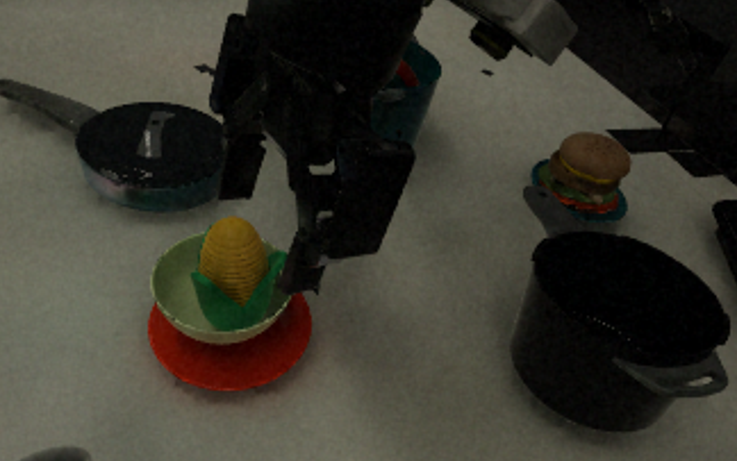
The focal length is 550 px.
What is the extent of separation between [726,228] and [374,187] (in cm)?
43.5

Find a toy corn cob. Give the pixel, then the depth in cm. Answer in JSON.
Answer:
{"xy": [242, 300], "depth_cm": 32.0}

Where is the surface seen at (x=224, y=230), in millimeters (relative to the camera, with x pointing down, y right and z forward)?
(0, -77, 303)

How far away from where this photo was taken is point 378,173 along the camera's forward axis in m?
0.233

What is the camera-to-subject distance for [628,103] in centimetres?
75.2

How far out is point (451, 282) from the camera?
0.428 metres

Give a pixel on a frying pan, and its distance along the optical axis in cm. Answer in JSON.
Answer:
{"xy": [130, 200], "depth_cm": 40.9}

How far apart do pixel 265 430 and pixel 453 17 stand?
729mm

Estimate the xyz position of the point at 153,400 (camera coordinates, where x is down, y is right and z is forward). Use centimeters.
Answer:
(9.6, -12.0, 31.4)

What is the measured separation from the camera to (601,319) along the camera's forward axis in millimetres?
409

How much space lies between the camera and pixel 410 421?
1.096 feet

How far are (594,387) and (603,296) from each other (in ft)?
0.358

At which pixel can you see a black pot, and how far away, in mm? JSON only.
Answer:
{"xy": [592, 350], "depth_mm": 298}

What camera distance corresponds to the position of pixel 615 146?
19.61 inches

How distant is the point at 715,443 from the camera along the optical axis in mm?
363

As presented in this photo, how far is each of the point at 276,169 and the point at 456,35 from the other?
1.452 feet

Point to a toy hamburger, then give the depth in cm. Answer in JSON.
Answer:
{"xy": [578, 164], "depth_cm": 49.1}

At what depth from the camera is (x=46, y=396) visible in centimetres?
30.5
